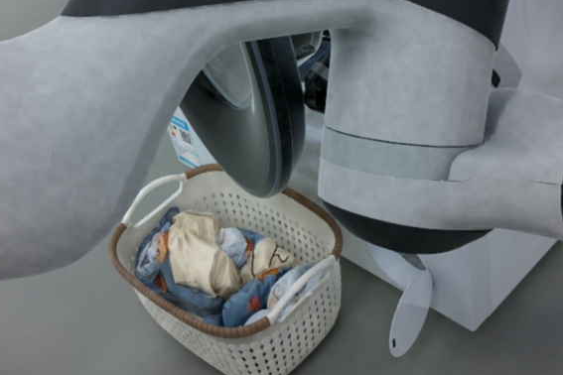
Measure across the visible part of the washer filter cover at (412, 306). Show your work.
Real size ≈ 10.8 cm
Opposite edges: (396, 357), (425, 270)
Size in pixels = √((425 - 396)² + (357 - 270)²) = 92 px
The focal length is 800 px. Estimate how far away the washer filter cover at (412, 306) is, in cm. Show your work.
Distance = focal length × real size / size in pixels = 800 × 10.8 / 92 = 93.9 cm
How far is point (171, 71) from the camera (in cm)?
37.1
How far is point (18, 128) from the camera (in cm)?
33.3
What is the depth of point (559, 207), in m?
0.448
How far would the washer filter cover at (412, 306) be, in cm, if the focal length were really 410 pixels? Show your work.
Distance = focal length × real size / size in pixels = 410 × 10.8 / 92 = 48.1 cm
